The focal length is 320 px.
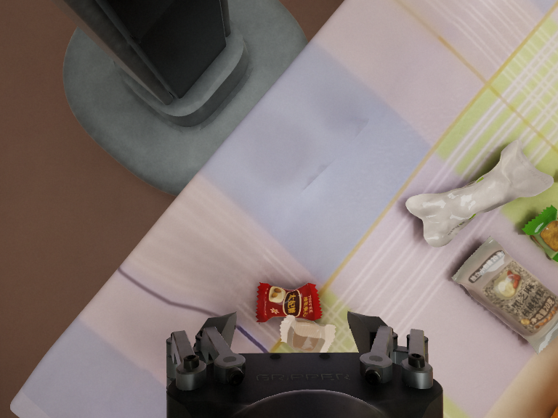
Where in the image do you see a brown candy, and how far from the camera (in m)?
(299,328), 0.237 m

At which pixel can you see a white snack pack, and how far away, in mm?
(517, 175), 247 mm

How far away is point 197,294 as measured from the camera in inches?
9.81

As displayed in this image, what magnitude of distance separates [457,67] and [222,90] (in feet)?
1.696

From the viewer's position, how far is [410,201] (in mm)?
236

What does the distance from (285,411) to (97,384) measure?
24.3 cm

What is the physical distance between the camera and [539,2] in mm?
253

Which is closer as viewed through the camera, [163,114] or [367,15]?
[367,15]

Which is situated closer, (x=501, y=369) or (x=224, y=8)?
(x=501, y=369)

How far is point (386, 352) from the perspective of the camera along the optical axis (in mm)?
120

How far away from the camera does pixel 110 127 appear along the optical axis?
72.6cm

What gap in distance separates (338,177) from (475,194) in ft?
0.328

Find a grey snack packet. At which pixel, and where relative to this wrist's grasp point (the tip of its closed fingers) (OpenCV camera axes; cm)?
(520, 307), offset (16.8, -0.1, 0.8)

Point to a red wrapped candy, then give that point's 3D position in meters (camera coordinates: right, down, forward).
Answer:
(276, 298), at (-0.002, 0.066, 0.233)

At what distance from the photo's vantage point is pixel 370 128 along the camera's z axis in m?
0.253

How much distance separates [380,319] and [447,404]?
0.139 metres

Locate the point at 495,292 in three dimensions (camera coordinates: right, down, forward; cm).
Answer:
(16.0, 6.2, 23.3)

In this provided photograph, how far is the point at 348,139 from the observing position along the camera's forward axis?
0.253 metres

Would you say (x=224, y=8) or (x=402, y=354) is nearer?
(x=402, y=354)

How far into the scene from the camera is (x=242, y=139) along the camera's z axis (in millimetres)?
248

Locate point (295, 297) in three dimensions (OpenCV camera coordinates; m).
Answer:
(0.012, 0.065, 0.233)
